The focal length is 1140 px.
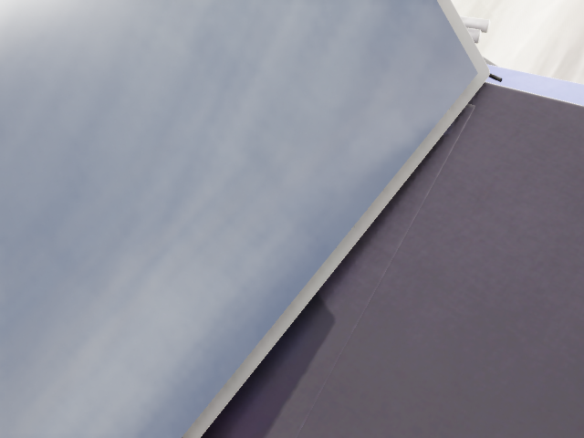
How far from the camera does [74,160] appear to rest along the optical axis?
0.441 metres

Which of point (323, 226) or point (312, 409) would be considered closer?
point (312, 409)

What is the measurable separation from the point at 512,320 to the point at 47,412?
0.752 feet

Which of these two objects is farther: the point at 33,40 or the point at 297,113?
the point at 297,113

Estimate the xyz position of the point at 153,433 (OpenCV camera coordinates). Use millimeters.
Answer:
(-56, 87, 464)

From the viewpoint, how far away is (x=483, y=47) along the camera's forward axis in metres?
2.372

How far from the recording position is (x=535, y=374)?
0.520m

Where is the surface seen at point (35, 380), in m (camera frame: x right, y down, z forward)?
(-0.095, 0.060, 0.423)

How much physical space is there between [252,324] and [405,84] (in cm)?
17.0

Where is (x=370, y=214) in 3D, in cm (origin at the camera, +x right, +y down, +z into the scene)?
(4.0, -0.2, 57.9)

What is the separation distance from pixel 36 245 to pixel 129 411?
0.079 metres

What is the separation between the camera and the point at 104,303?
1.472 ft

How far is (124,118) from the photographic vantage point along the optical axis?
46.1 centimetres

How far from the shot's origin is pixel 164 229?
0.474 m

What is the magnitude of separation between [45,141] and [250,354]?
141 mm

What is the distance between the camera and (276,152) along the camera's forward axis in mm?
527

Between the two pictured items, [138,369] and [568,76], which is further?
[568,76]

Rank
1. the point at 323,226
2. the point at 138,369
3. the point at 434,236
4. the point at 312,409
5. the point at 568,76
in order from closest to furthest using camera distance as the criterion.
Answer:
the point at 138,369 → the point at 312,409 → the point at 323,226 → the point at 434,236 → the point at 568,76

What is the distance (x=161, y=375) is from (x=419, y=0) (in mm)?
265

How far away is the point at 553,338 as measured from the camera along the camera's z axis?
1.754ft

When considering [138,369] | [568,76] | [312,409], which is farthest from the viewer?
[568,76]

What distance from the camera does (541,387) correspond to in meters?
0.515

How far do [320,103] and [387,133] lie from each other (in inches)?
2.09
